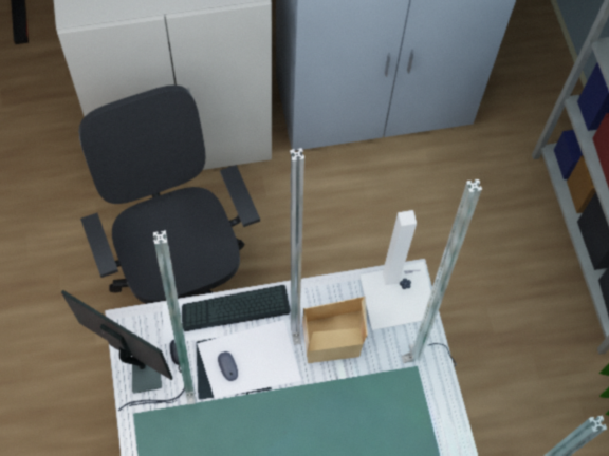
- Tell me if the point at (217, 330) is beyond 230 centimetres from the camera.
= Yep
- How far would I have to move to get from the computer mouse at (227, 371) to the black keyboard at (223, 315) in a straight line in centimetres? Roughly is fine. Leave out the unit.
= 21
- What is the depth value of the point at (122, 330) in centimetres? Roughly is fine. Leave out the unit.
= 314
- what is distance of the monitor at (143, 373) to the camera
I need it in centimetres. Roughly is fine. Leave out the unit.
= 341
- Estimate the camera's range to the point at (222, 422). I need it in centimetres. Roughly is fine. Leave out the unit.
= 335
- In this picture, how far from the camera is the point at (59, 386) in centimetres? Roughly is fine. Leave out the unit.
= 415
